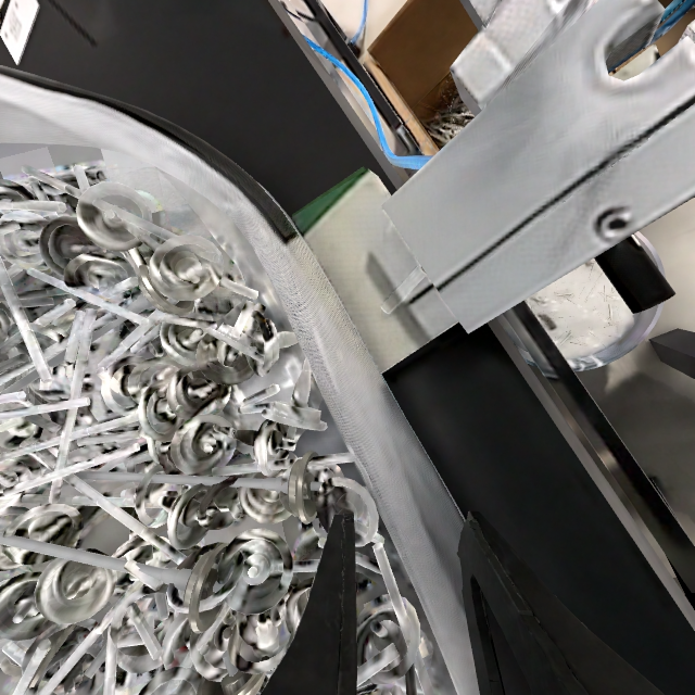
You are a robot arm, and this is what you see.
Depth-wise, which is further back, the spot at pixel (239, 258) or the valve @ (205, 586)? The spot at pixel (239, 258).
Note to self: check how much farther the spot at pixel (49, 666) is from the camera than the spot at pixel (450, 618). Report lengths in centimeters. About 3.4 cm.
Need depth of the translucent plastic bag @ (373, 431) from the camera. Report lengths in centimeters. About 15.0 cm.
How far is the translucent plastic bag @ (373, 431) away from the valve @ (205, 586), in centimeters? About 9.4 cm.
So is the spot at pixel (407, 87) further from the camera than 50 cm, would you say? Yep.
Work out which of the spot at pixel (551, 260) and the spot at pixel (416, 621) is closer to the camera. The spot at pixel (551, 260).
